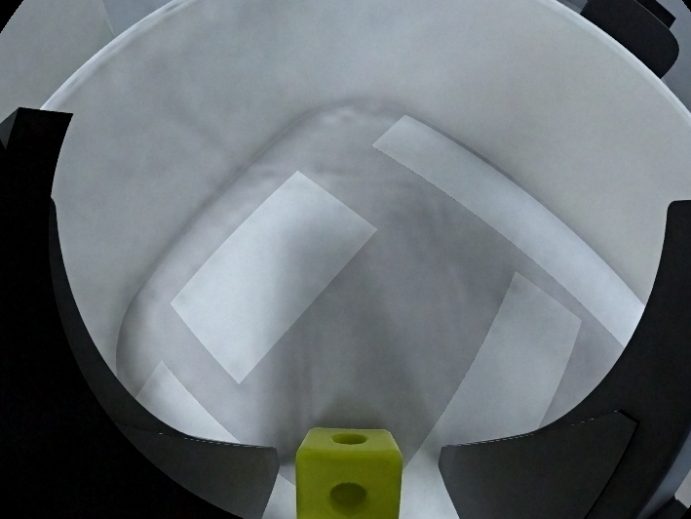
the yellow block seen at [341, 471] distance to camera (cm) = 7
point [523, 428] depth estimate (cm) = 10
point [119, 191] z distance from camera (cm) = 9
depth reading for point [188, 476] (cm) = 4
